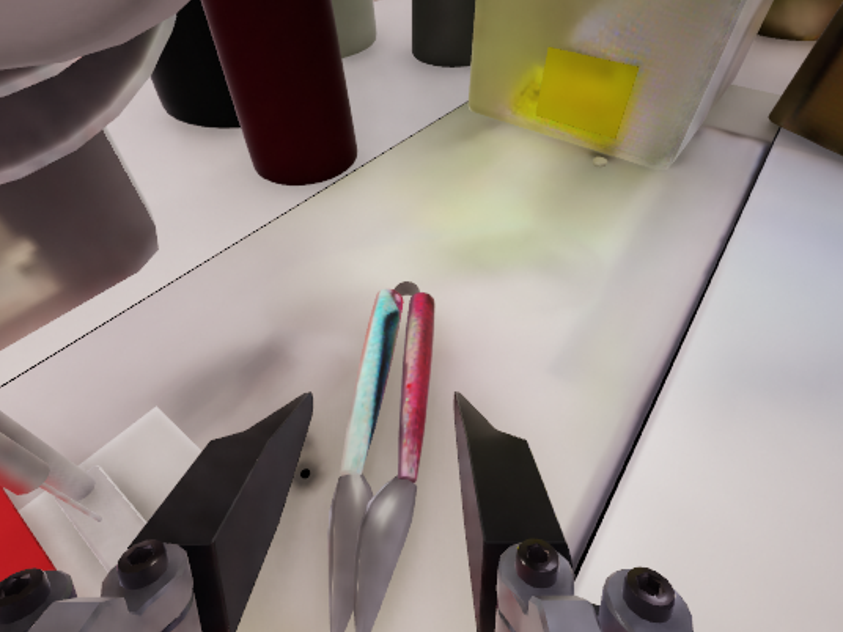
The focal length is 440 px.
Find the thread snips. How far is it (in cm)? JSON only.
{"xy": [375, 533], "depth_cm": 10.3}
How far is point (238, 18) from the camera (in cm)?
16.3
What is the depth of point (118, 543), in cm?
10.1
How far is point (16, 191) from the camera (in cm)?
4.8
